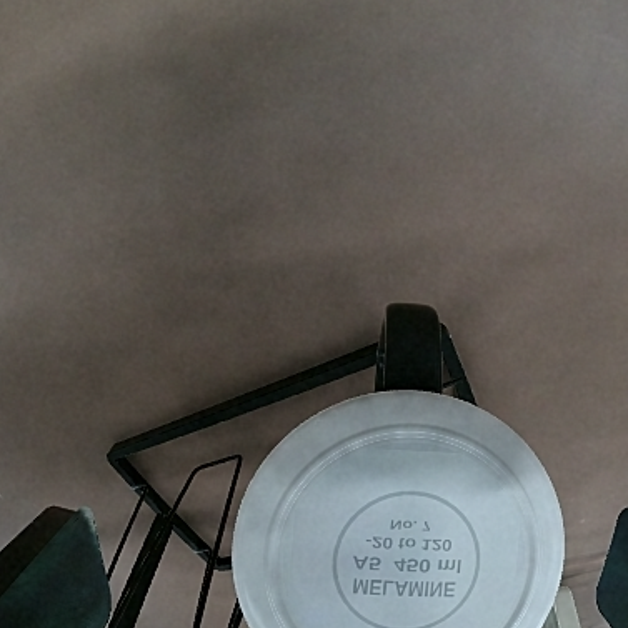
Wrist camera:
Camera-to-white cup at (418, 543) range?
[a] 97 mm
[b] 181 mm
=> a
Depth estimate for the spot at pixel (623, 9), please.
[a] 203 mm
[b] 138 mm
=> b
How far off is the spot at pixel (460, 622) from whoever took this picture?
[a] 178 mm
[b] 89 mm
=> b
